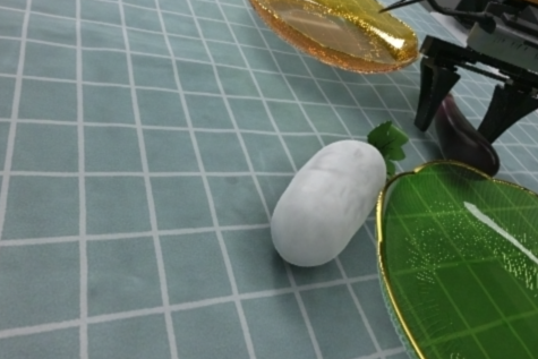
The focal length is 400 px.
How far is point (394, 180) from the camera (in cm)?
29.8
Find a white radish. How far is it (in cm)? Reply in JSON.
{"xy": [297, 223], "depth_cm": 24.0}
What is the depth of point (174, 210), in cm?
26.0
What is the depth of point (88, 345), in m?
0.188
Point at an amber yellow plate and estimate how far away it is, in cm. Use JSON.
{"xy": [300, 0], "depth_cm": 59.4}
